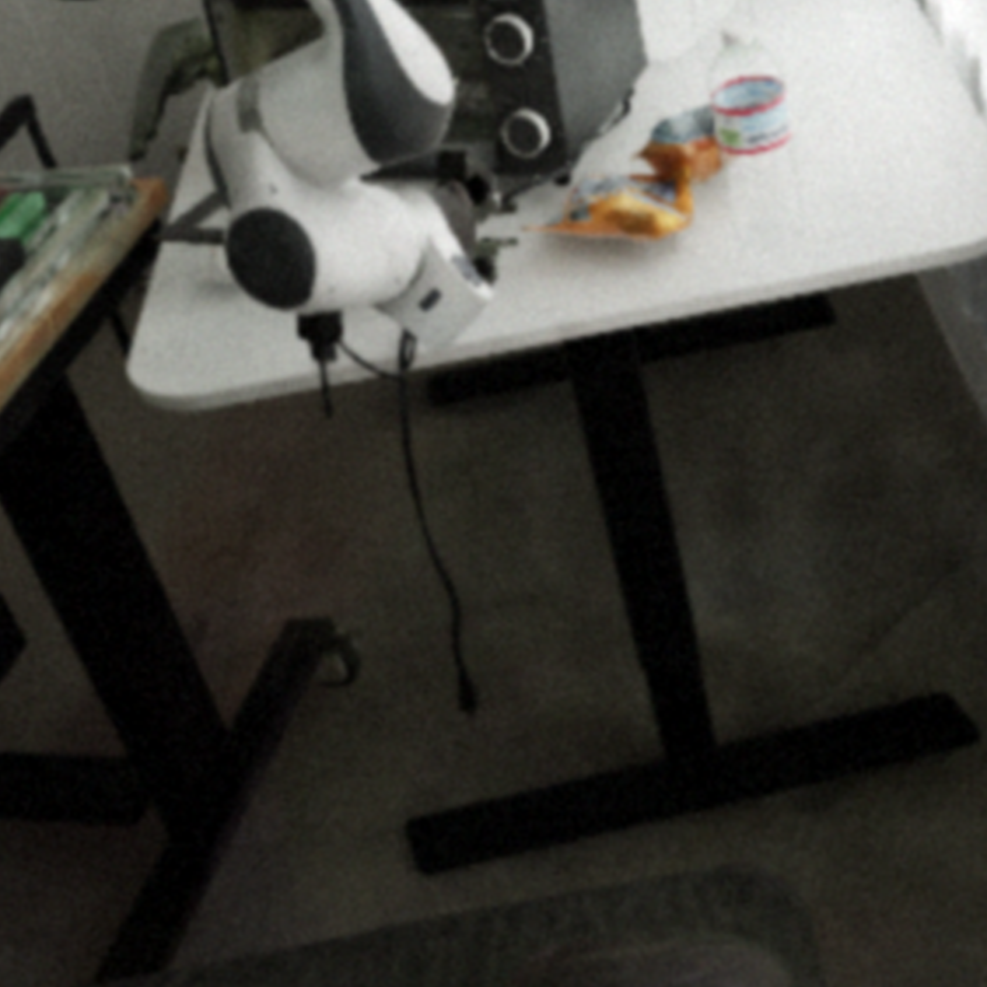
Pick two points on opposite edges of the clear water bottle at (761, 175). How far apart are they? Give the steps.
Physical size ≈ 17.9 cm
Endpoints: (740, 45), (774, 251)
Size in pixels = √((774 − 740)² + (251 − 45)²) = 209 px
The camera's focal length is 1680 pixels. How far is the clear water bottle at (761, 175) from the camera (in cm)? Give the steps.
Depth = focal length × physical size ÷ size in pixels = 1680 × 17.9 ÷ 209 = 143.9 cm
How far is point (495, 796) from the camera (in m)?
1.998
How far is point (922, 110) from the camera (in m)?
1.600
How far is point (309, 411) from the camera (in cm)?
272.9
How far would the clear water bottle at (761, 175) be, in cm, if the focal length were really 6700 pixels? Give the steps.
Depth = focal length × physical size ÷ size in pixels = 6700 × 17.9 ÷ 209 = 573.8 cm
